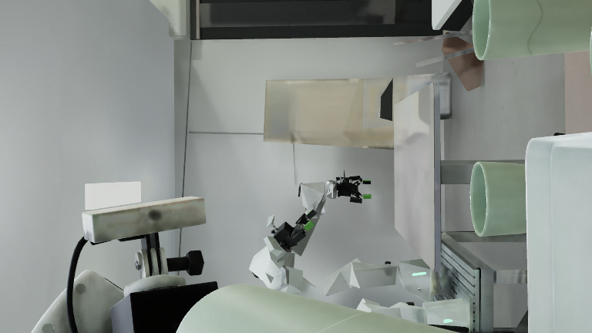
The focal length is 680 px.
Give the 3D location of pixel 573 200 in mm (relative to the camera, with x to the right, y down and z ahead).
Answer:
(272, 33, 669)

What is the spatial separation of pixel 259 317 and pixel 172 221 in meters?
0.199

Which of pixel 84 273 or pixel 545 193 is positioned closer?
pixel 84 273

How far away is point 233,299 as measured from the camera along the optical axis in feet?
0.969

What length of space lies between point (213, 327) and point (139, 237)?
0.193 m

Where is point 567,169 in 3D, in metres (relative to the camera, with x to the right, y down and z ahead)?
(0.266, 0.003, 0.670)

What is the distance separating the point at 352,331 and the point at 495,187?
0.594m

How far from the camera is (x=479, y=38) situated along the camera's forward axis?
0.820m

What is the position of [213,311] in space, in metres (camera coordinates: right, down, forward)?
(-0.036, 0.062, 0.296)

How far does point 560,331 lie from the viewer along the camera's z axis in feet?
2.200

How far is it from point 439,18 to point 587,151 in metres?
1.430

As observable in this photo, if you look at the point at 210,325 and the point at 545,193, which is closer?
the point at 210,325

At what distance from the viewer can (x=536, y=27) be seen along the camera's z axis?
74.2cm

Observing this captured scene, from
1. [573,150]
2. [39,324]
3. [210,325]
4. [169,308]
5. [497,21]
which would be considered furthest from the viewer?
[497,21]

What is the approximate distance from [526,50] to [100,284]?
1.748 feet

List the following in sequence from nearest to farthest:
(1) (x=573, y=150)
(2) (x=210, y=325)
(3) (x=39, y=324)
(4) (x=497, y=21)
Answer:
1. (2) (x=210, y=325)
2. (3) (x=39, y=324)
3. (1) (x=573, y=150)
4. (4) (x=497, y=21)

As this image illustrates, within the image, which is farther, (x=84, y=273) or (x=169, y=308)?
(x=84, y=273)

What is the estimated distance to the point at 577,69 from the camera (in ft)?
3.008

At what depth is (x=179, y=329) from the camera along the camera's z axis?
31.2 cm

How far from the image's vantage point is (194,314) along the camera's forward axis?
309 millimetres

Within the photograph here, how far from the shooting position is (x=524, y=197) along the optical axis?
76.5 cm

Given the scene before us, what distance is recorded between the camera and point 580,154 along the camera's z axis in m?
0.666

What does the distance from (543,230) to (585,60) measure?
1.061 ft
